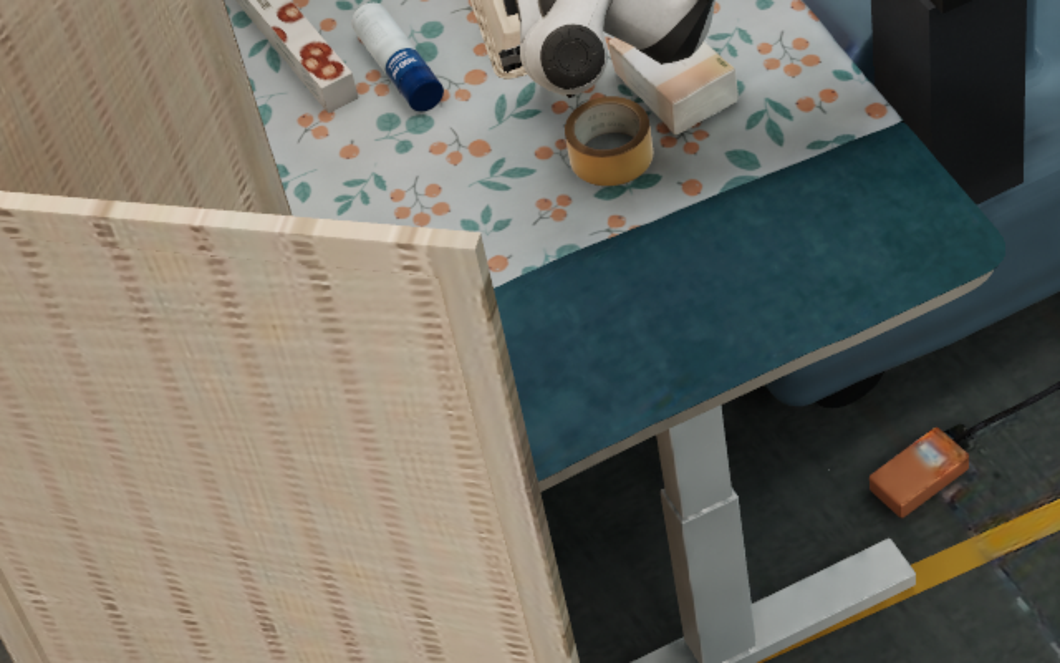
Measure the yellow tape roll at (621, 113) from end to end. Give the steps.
True size ≈ 10.8 cm
Edge pixels: (602, 97), (616, 185)
Size in pixels = sqrt((616 - 602)^2 + (185 - 97)^2) = 89 px
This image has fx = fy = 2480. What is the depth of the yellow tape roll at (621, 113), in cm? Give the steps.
Distance from the camera = focal length * true size / size in pixels = 2480 * 10.8 / 89 = 300.9 cm
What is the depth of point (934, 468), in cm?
343.4
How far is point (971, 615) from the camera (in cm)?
331.3
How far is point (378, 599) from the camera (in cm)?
186.2
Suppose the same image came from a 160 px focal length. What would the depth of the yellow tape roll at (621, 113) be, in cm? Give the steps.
Distance from the camera = focal length * true size / size in pixels = 160 * 10.8 / 89 = 19.4 cm
